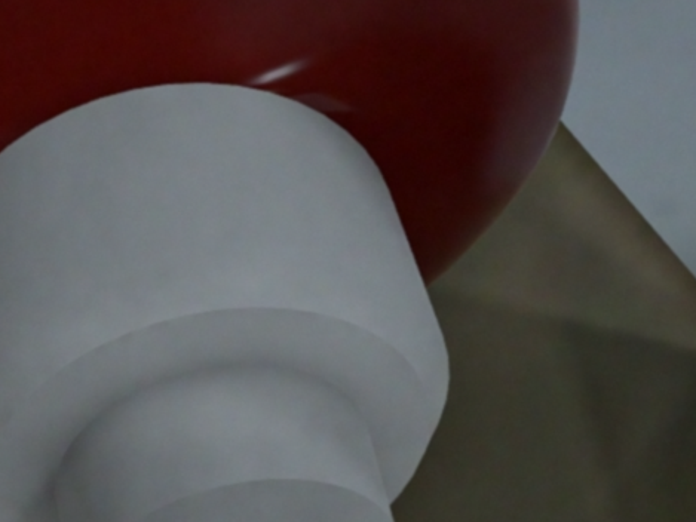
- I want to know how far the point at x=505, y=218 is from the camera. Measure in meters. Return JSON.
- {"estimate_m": 0.183}
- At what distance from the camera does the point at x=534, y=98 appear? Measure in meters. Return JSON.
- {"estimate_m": 0.139}
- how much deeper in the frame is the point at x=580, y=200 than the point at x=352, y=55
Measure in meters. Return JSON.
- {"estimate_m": 0.066}
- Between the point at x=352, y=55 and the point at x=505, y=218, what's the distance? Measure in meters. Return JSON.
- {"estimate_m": 0.067}
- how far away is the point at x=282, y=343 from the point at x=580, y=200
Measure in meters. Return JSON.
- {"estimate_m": 0.091}
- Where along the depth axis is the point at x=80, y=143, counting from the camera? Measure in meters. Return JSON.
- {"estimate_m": 0.108}
